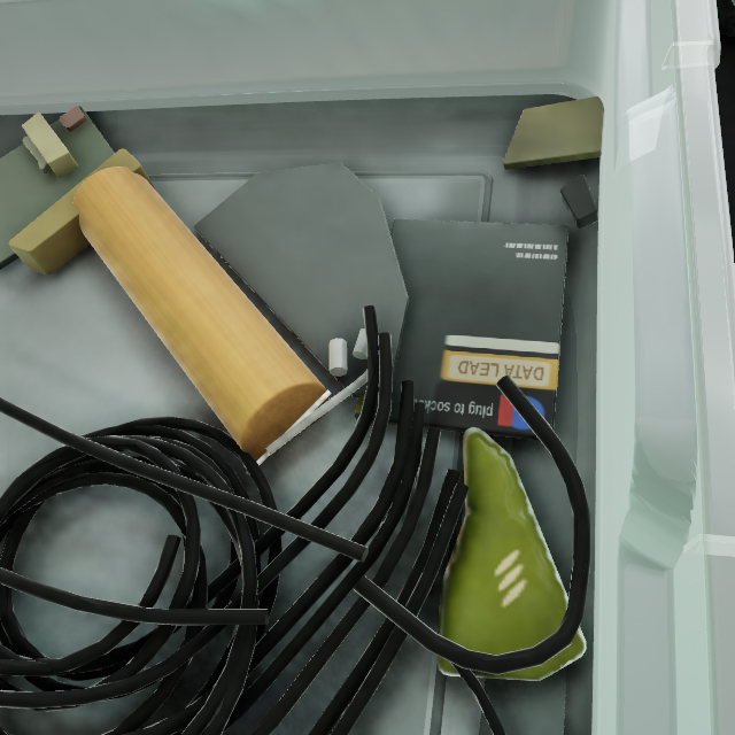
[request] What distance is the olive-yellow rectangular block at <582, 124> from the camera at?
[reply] 36.3 cm
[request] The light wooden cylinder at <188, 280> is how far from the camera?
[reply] 33.5 cm
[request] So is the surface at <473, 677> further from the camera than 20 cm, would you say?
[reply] yes
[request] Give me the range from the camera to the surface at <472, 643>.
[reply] 26.5 cm
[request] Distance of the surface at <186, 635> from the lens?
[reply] 27.1 cm
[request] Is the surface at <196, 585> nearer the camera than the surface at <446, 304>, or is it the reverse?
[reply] the surface at <196, 585>
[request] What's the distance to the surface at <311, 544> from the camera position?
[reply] 30.1 cm
